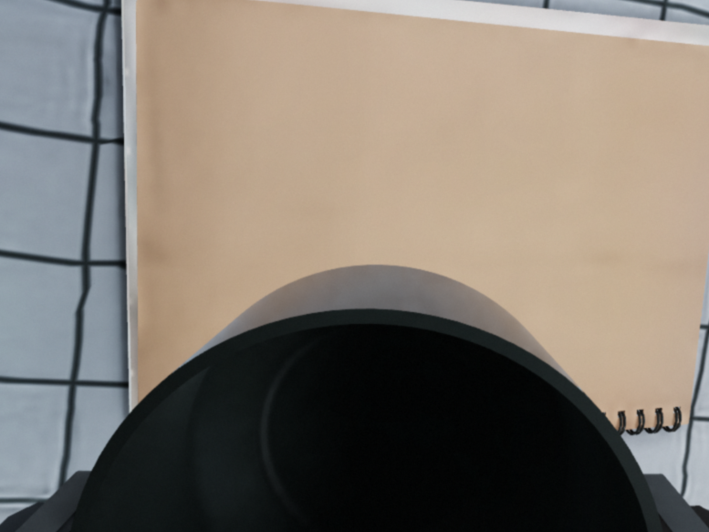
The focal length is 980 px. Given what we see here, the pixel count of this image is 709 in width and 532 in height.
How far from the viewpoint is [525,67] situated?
32.7 centimetres

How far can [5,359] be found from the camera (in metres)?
0.30

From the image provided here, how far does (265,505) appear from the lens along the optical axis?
0.18 m

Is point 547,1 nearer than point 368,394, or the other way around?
point 368,394

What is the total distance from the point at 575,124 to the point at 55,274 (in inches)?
6.96

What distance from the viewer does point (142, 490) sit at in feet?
0.48

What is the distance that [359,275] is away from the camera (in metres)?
0.15

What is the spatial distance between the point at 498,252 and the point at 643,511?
0.22 metres

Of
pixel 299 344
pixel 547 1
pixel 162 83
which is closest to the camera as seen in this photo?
pixel 299 344

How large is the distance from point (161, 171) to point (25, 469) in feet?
0.33

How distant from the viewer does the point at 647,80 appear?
342mm

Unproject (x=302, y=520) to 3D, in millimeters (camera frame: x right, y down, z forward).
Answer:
(-10, 49, 185)

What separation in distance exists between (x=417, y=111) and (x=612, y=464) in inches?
8.11

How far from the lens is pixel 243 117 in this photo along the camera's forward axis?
0.30 meters

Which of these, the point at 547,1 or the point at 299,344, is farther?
the point at 547,1

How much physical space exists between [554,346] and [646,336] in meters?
0.04

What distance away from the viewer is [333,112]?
0.31m

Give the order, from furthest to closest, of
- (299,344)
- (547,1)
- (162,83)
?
(547,1) → (162,83) → (299,344)

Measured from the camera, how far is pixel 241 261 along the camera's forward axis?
1.008 ft

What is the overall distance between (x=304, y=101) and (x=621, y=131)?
11.5 cm

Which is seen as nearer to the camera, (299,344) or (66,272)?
(299,344)

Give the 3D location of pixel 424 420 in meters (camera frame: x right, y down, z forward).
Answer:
(0.013, 0.029, 0.182)

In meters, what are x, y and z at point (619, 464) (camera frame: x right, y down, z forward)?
(0.033, 0.025, 0.120)
